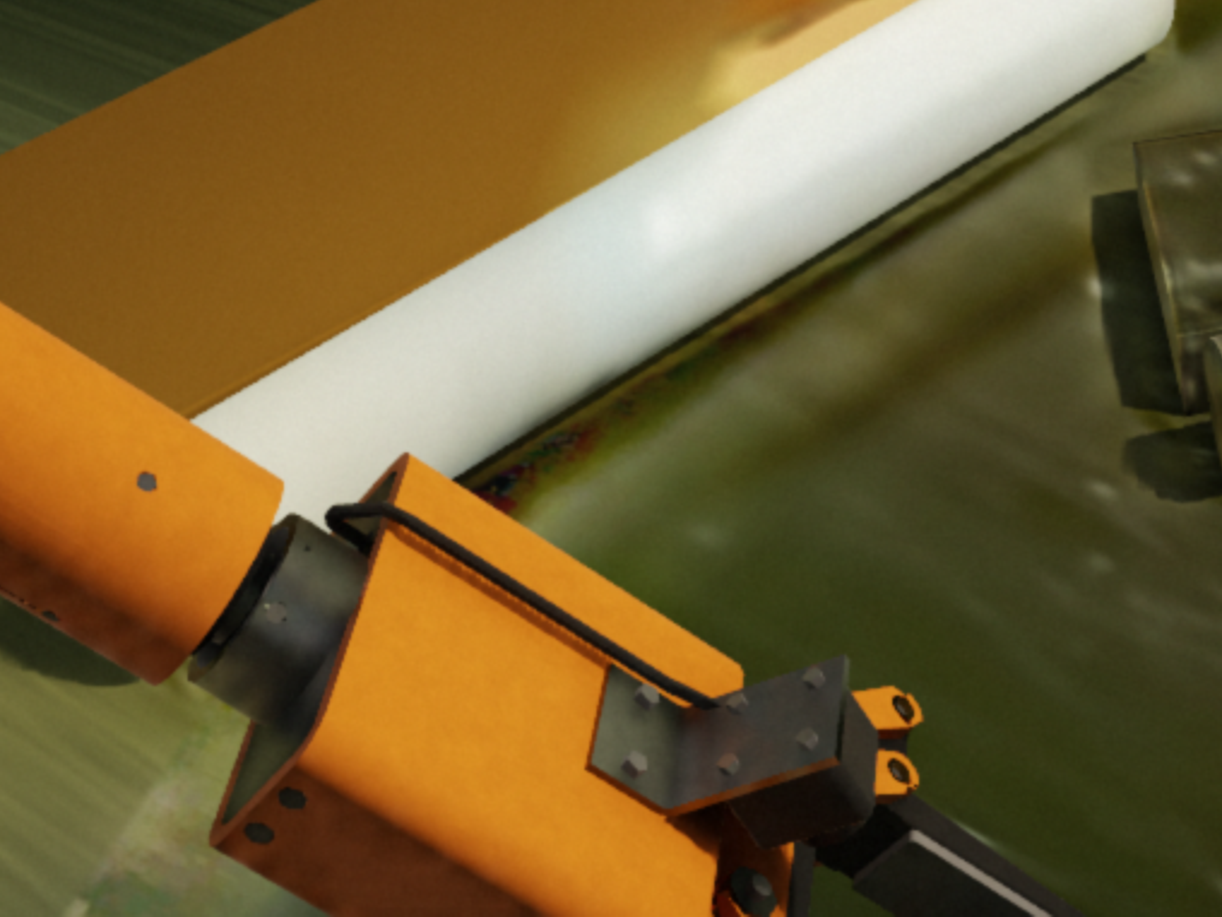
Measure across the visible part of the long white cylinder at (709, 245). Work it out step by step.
Actual size ≈ 6.4 cm
Edges: (655, 151), (741, 300)
Size in pixels = sqrt((741 - 655)^2 + (300 - 151)^2) = 172 px
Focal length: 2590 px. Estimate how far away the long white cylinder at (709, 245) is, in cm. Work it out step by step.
Distance = focal length * actual size / size in pixels = 2590 * 6.4 / 172 = 96.4 cm
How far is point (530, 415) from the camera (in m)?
0.932
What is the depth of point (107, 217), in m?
1.070
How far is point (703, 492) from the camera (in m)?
0.908
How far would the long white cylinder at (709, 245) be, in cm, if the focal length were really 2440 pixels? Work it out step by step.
Distance = focal length * actual size / size in pixels = 2440 * 6.4 / 172 = 90.8 cm
